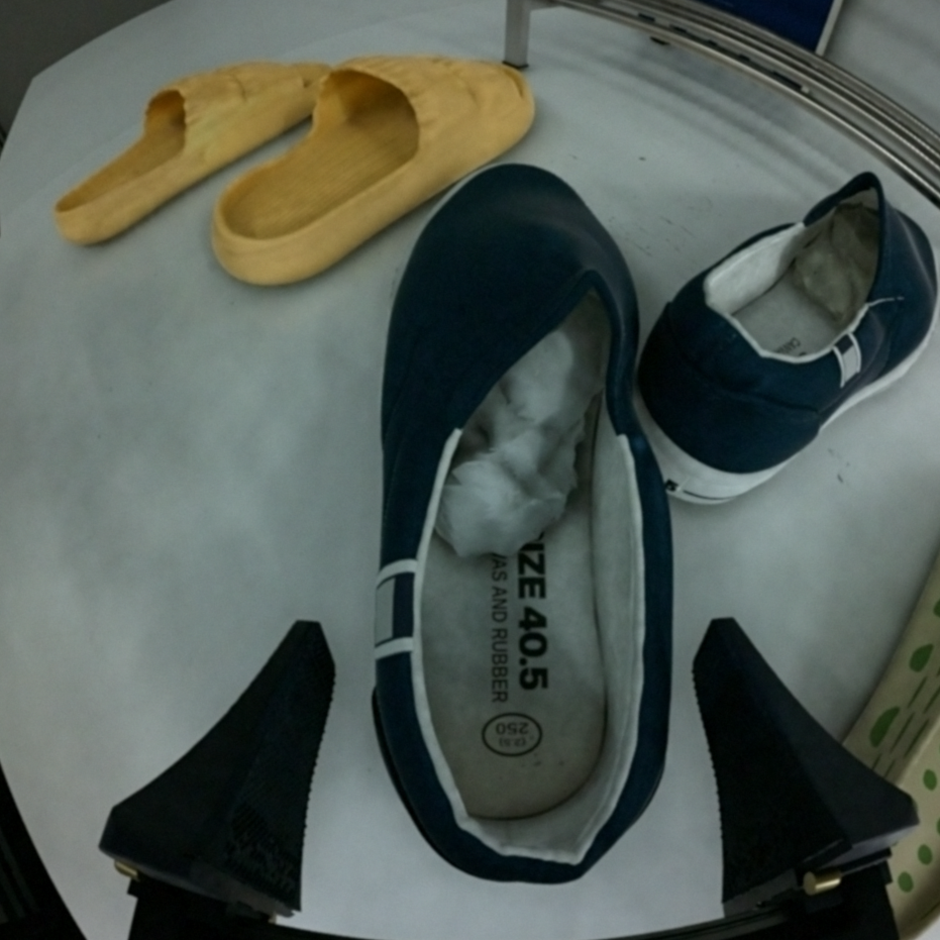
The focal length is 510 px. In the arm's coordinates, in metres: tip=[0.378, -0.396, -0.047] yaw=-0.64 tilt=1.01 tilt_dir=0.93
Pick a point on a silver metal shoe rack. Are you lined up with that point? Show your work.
Silver metal shoe rack: at (519, 1)
Spot straight below the gripper: (509, 650)
Error right in the image ≈ 0.021 m
Error up in the image ≈ 0.446 m
Image right, in the arm's axes = (cos(yaw), sin(yaw)) = (cos(-0.64), sin(-0.64)) = (0.802, -0.597)
Image up, in the arm's axes = (-sin(yaw), cos(yaw)) = (0.597, 0.802)
Move = error right × image right + error up × image up = 0.021 × (0.802, -0.597) + 0.446 × (0.597, 0.802) = (0.283, 0.345) m
Goal = tip + move = (0.378, -0.396) + (0.283, 0.345) = (0.661, -0.051) m
Length of the move = √(0.283² + 0.345²) = 0.446 m
Lined up (within 0.02 m)? 0.446 ≥ 0.02, so no
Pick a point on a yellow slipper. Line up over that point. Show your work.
Yellow slipper: at (386, 110)
Spot straight below the gripper: (509, 650)
Error right in the image ≈ -0.072 m
Error up in the image ≈ 0.324 m
Image right, in the arm's axes = (cos(yaw), sin(yaw)) = (cos(-0.64), sin(-0.64)) = (0.802, -0.597)
Image up, in the arm's axes = (-sin(yaw), cos(yaw)) = (0.597, 0.802)
Move = error right × image right + error up × image up = -0.072 × (0.802, -0.597) + 0.324 × (0.597, 0.802) = (0.136, 0.303) m
Goal = tip + move = (0.378, -0.396) + (0.136, 0.303) = (0.514, -0.093) m
Length of the move = √(0.136² + 0.303²) = 0.332 m
Already lined up (within 0.02 m)? 0.332 ≥ 0.02, so no
